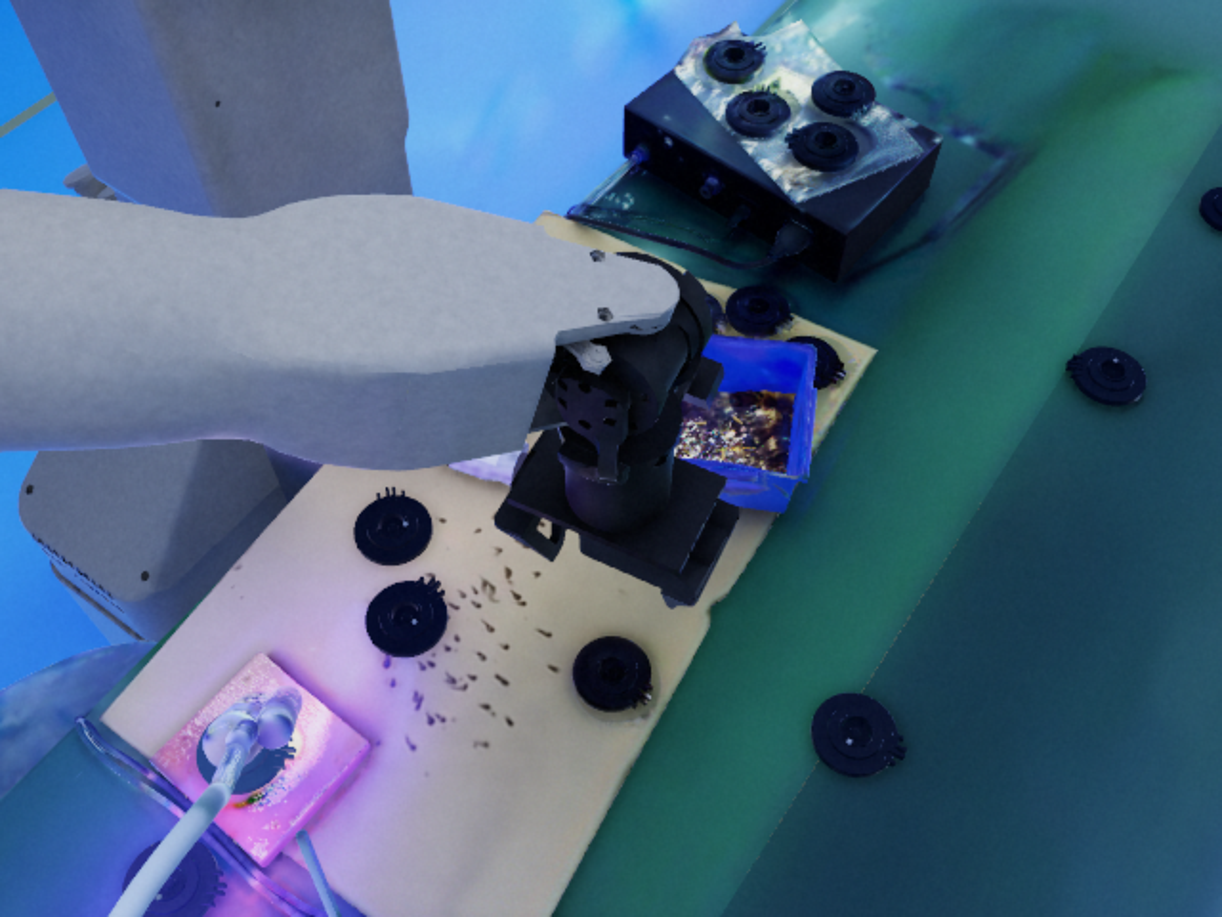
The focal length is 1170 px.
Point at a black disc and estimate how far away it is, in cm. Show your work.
Position in the image: (844, 747)
Opposite edges: (834, 695), (874, 774)
Span in pixels = sqrt((874 - 834)^2 + (774 - 695)^2) = 89 px
True span ≈ 5.4 cm
Distance = focal length * true span / span in pixels = 1170 * 5.4 / 89 = 71.0 cm
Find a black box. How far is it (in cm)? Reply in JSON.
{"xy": [650, 134], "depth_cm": 98.4}
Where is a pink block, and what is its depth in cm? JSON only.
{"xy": [268, 809], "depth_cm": 69.4}
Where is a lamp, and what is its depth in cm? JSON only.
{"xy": [266, 715], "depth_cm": 59.1}
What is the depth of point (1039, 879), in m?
0.692
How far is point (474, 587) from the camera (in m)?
0.793
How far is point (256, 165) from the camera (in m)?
0.767
